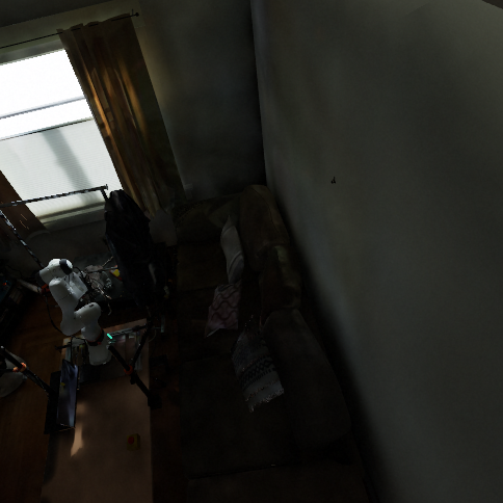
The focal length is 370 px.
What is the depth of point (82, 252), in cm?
399.8
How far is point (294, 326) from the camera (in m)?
2.29
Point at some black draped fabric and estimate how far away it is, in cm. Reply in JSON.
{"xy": [125, 218], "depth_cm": 248.8}
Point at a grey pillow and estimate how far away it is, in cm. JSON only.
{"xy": [227, 236], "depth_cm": 322.2}
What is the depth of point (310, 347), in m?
2.18
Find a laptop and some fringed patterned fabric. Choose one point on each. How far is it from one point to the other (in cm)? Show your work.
Laptop: at (63, 408), depth: about 217.4 cm
Fringed patterned fabric: at (246, 347), depth: about 237.3 cm
Difference in the image plane: about 112.2 cm
Depth difference = 237.3 - 217.4 = 19.9 cm
Straight-line distance = sqrt(difference in the image plane^2 + depth difference^2) = sqrt(112.2^2 + 19.9^2) = 114.0 cm
